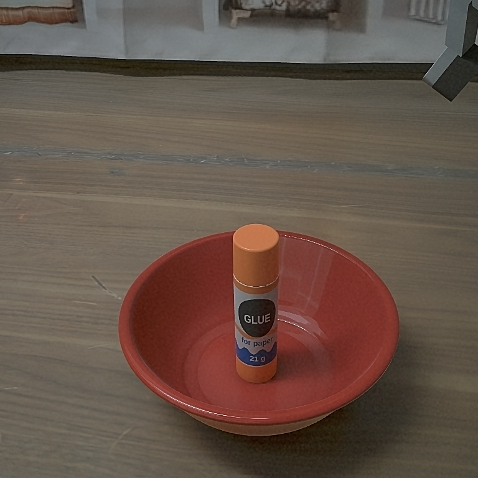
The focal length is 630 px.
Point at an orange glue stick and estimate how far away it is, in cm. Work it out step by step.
Location: (252, 312)
Endpoints: (235, 328), (277, 328)
Apparent size = 277 - 235 = 42 px
Physical size ≈ 2.5 cm
Depth = focal length × physical size / apparent size = 630 × 2.5 / 42 = 37.5 cm
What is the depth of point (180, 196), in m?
0.575
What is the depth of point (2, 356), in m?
0.419
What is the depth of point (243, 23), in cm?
76.0
